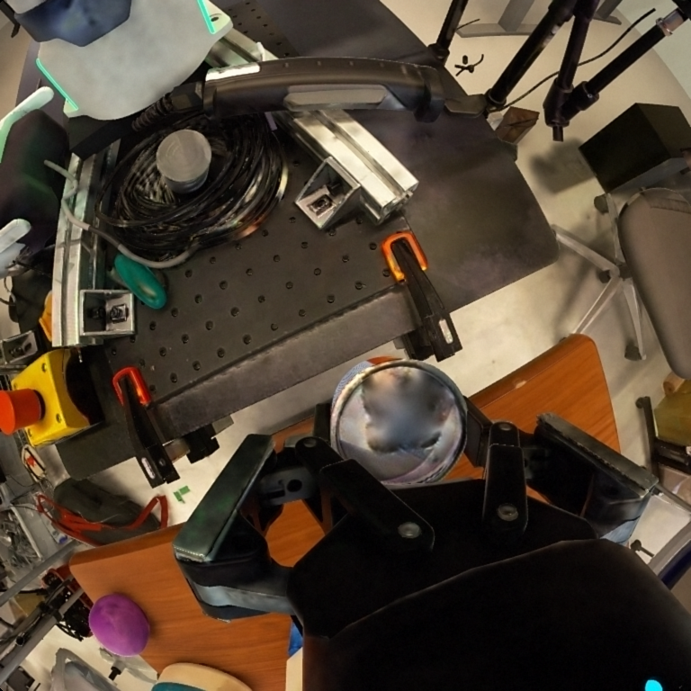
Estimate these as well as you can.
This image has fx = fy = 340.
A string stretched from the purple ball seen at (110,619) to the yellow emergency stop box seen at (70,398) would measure 22 centimetres.
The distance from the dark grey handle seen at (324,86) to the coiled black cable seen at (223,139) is 11 centimetres.
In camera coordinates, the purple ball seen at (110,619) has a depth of 18 centimetres.
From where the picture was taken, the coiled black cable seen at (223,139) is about 25 centimetres away.
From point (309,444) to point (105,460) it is 30 centimetres.
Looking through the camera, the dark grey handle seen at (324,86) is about 20 centimetres away.
